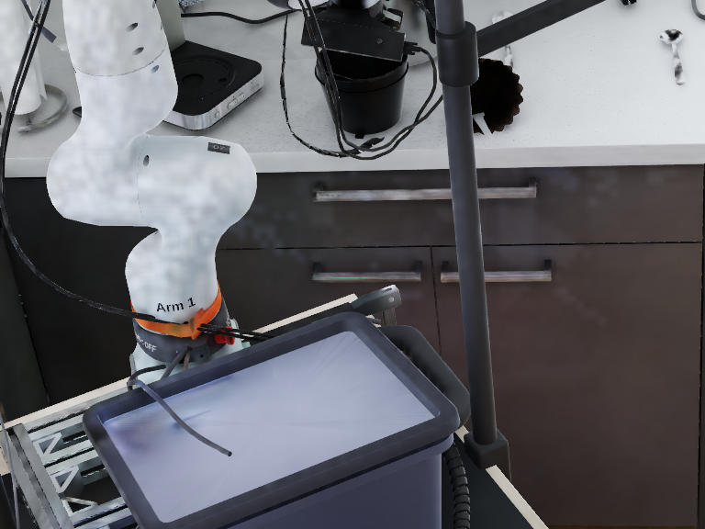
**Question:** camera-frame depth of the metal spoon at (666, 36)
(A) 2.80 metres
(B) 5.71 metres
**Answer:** A

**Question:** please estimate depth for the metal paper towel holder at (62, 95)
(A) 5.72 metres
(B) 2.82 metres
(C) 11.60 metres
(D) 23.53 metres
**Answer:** B

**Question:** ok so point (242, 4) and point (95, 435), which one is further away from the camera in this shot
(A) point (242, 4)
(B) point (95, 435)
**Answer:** A

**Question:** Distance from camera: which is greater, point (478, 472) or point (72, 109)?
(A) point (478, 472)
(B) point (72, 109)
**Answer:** B

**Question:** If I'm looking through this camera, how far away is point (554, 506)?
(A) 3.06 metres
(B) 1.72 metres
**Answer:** A

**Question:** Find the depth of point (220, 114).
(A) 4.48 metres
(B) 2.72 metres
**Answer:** B

